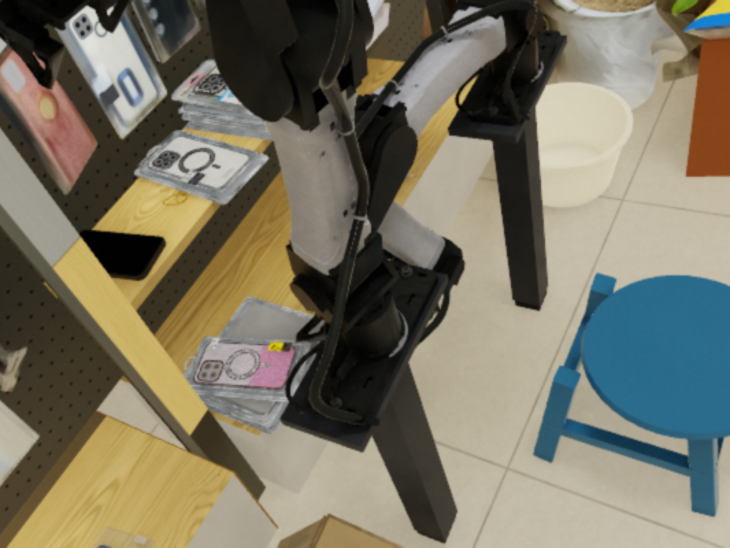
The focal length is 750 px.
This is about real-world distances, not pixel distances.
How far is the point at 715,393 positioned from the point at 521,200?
15.46 inches

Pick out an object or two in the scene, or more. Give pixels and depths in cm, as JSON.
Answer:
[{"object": "pack", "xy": [262, 417], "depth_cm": 109.3}, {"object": "blue stool", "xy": [644, 350], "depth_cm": 103.9}]

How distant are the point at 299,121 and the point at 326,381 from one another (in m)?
0.334

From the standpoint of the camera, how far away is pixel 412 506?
105.6 cm

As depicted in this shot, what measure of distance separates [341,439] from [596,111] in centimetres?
108.0

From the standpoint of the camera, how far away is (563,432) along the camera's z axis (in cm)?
111.2

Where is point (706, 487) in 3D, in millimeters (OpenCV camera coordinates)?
(469, 293, 1034)

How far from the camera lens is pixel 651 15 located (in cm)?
144.4

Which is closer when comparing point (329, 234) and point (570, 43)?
point (329, 234)

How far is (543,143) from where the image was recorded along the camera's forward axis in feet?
5.338

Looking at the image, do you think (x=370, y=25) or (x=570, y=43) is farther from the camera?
(x=570, y=43)

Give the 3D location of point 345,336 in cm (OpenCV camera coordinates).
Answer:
(-1.9, 6.3, 75.2)

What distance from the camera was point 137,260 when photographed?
0.978 m

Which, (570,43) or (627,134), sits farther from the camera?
(570,43)

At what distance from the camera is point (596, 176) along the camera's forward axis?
4.741 ft

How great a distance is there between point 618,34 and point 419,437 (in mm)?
976

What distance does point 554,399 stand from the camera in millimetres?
1073

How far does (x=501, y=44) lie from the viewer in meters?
0.918
